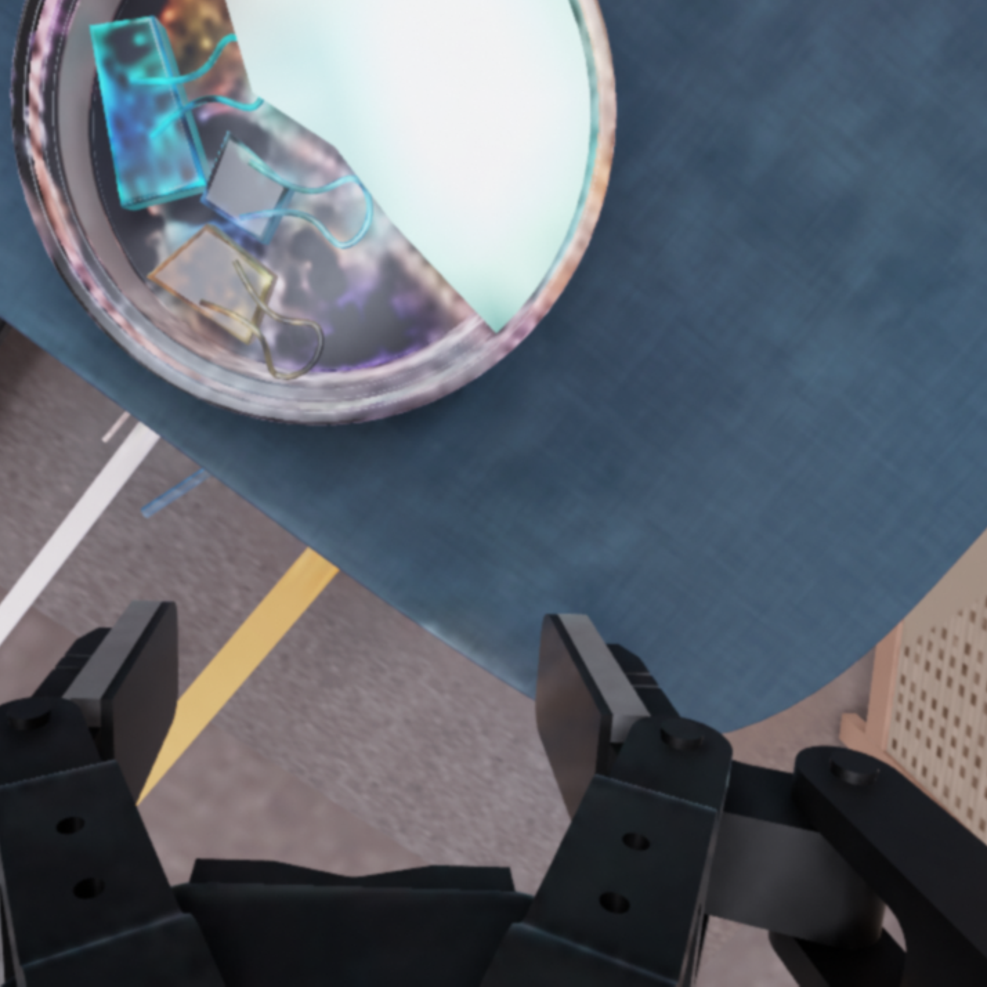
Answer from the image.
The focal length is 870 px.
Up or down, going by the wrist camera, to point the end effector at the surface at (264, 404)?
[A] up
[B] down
[A]
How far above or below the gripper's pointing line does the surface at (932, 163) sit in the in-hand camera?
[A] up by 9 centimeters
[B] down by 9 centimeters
[A]
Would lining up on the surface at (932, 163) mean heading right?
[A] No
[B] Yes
[B]
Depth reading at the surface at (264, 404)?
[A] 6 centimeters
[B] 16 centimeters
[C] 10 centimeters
[B]
